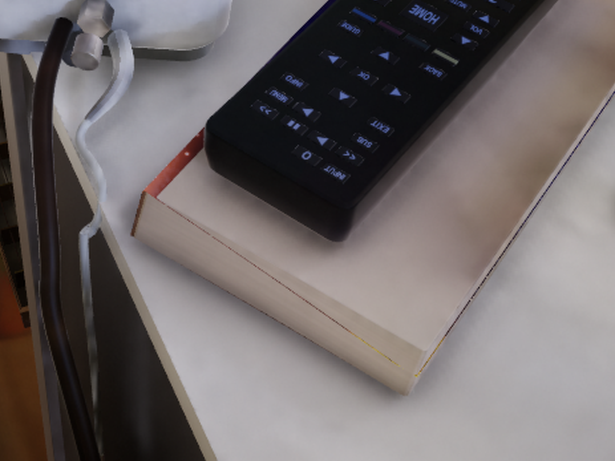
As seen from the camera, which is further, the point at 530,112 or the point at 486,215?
the point at 530,112

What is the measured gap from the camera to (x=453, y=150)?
0.439 m

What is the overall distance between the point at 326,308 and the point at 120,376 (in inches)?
6.99

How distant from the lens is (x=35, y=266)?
67.5 cm

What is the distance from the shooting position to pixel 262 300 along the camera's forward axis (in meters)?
0.422

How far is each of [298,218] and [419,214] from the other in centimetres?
4.1

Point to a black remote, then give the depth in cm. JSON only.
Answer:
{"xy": [444, 33], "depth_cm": 43.8}

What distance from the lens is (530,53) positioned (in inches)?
18.53

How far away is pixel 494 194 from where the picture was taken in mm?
428

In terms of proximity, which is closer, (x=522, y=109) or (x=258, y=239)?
(x=258, y=239)

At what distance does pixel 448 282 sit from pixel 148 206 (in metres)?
0.099

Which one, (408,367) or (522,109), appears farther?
(522,109)

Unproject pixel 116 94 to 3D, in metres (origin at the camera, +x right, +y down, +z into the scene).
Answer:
(-0.067, -0.047, 0.455)

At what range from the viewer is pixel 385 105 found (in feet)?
1.363

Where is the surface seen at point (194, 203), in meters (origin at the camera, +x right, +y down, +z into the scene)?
(-0.036, -0.008, 0.415)

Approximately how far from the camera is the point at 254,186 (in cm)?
40.8

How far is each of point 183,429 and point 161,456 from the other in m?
0.061

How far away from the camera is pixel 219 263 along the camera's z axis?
1.381 ft
